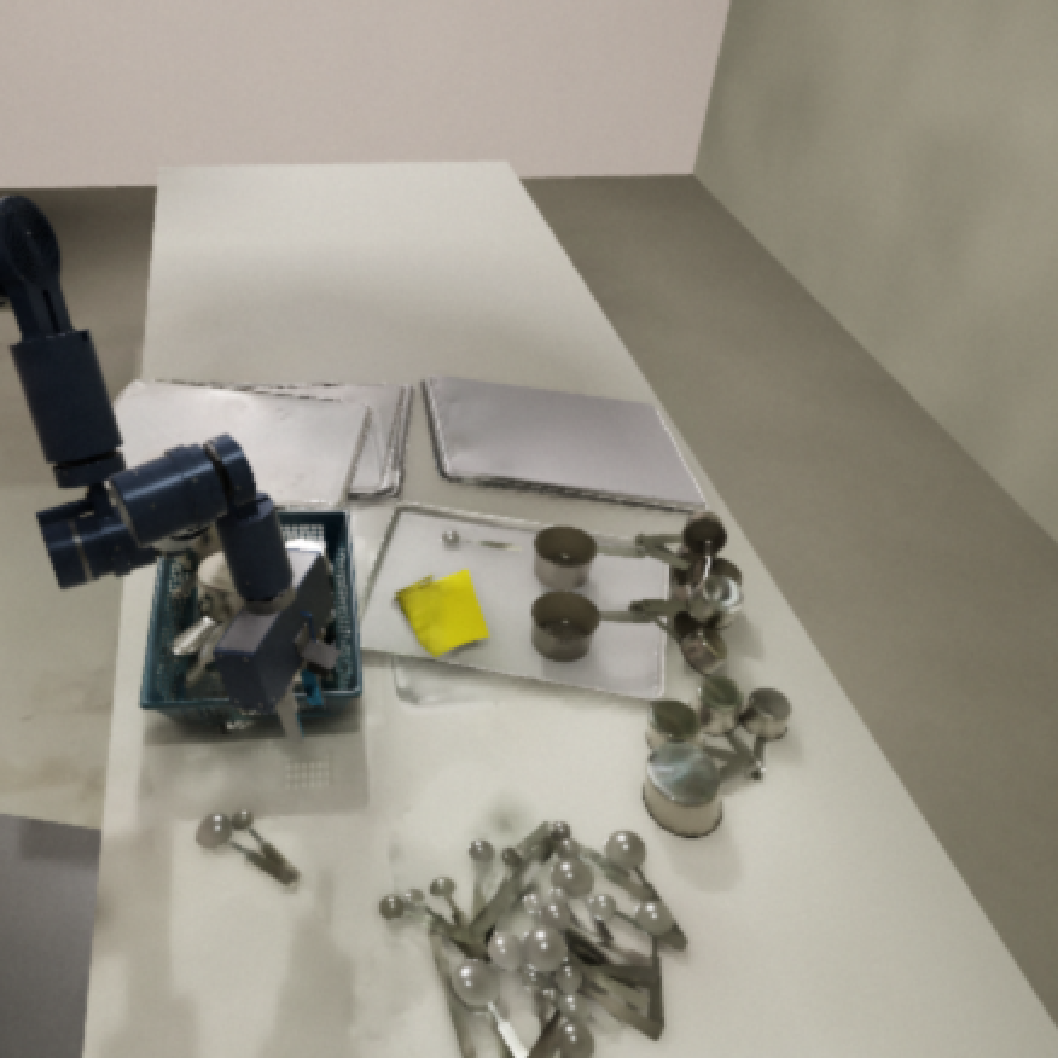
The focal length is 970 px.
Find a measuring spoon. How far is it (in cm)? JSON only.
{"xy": [211, 839], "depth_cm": 103.4}
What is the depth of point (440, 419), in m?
1.639
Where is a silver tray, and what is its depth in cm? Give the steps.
Location: (595, 426)
Edges: (437, 423), (683, 458)
Span in pixels = sqrt((683 - 437)**2 + (458 - 423)**2) = 248 px
True span ~ 40.6 cm
Depth = focal length * true span / span in pixels = 970 * 40.6 / 248 = 158.8 cm
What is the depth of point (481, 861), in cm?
103.4
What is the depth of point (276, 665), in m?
0.917
